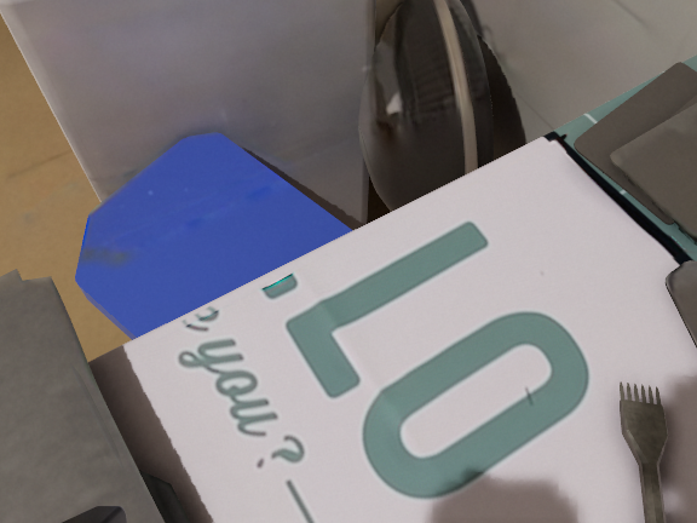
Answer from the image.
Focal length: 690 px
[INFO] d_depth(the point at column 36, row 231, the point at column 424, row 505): 38.0 in
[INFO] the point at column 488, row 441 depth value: 10.8 in
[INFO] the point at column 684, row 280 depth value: 12.2 in
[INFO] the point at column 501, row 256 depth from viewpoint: 12.6 in
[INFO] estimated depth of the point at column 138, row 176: 27.8 in
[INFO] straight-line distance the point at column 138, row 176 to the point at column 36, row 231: 24.5 in
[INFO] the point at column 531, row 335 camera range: 11.7 in
